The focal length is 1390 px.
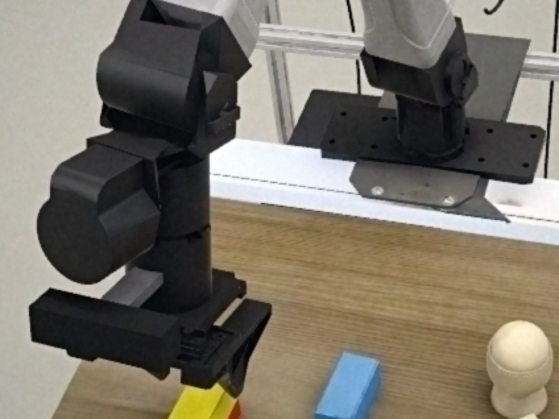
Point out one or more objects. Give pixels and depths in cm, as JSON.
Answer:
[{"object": "blue block", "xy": [344, 405], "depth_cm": 102.8}, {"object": "wooden egg", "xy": [524, 339], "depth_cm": 99.4}, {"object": "wooden cup", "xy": [510, 399], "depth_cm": 104.0}]

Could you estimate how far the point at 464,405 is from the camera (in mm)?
1053

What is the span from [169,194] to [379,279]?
33.4 cm

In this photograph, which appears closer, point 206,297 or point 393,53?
point 206,297

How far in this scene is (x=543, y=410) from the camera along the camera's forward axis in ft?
3.417

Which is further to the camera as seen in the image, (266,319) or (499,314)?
(499,314)

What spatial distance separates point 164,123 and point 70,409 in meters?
0.334

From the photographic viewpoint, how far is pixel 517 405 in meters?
1.037

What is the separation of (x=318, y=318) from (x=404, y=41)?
235 millimetres

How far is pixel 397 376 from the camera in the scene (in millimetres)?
1081

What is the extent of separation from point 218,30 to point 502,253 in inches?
16.64

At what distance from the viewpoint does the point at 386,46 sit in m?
1.142

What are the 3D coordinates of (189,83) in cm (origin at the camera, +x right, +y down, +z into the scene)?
(-5.3, -7.4, 81.9)

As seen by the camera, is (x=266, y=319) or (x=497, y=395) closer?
(x=266, y=319)

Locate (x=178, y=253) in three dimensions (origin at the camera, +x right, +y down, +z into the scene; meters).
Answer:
(-0.064, 0.028, 0.885)

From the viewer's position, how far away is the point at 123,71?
2.754ft

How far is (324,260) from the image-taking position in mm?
1179

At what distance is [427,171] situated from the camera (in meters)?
1.254
